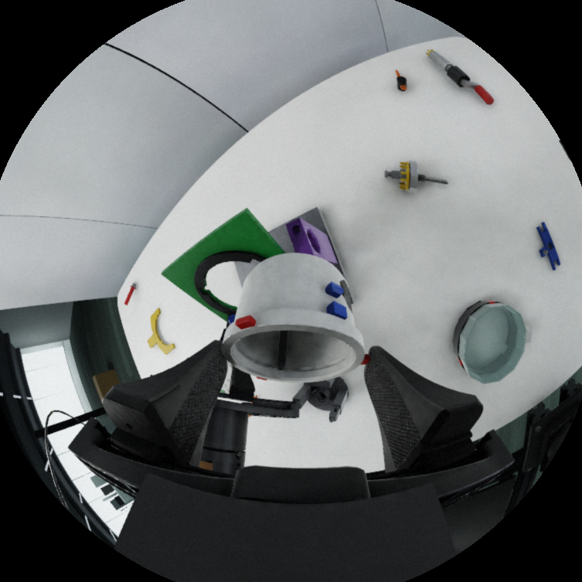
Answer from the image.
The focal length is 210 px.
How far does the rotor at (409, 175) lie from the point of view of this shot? 18.0 centimetres
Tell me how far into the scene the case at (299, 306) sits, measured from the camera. 9.5 centimetres
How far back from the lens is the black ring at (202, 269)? 17.5 centimetres
